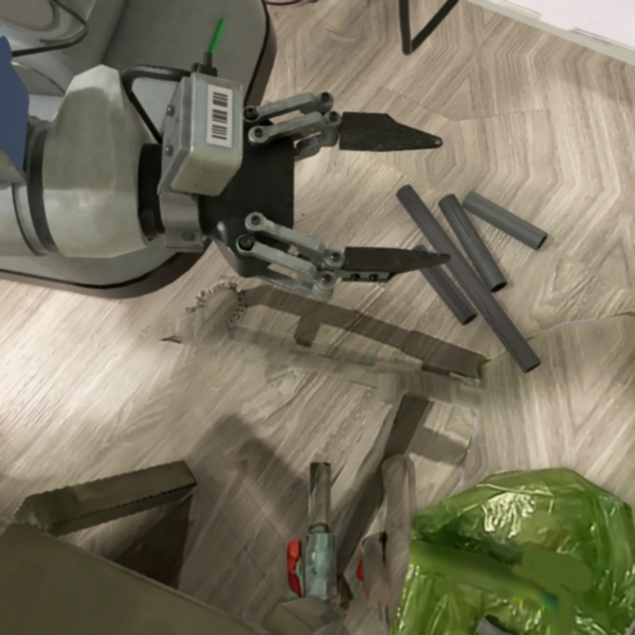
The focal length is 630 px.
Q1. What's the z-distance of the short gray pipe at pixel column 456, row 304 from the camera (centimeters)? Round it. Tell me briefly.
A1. Maybe 84 cm.

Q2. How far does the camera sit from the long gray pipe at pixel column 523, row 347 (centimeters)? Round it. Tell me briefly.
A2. Somewhere near 80 cm.

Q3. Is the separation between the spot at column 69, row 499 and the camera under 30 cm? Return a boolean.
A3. False

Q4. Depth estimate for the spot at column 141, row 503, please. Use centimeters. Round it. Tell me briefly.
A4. About 79 cm from the camera.

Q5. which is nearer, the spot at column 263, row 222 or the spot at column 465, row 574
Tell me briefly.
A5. Closer: the spot at column 263, row 222

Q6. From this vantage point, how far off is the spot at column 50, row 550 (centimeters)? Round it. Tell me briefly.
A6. Maybe 65 cm.

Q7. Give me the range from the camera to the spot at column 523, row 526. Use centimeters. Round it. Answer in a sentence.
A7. The spot at column 523, row 526 sits about 75 cm away.

